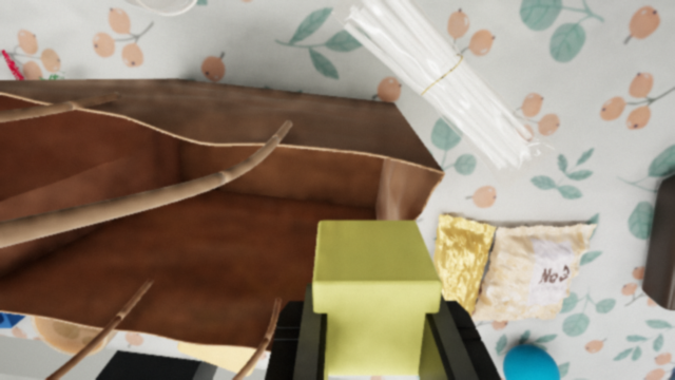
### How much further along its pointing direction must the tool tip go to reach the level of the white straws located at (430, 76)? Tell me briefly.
0.243 m ahead.

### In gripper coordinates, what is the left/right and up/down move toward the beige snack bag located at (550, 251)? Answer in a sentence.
Shift 0.209 m right and 0.125 m down.

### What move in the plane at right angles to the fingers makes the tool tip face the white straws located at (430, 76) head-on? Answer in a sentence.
I'd say 0.071 m right and 0.047 m up.

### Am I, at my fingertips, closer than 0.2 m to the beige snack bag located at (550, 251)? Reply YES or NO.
NO

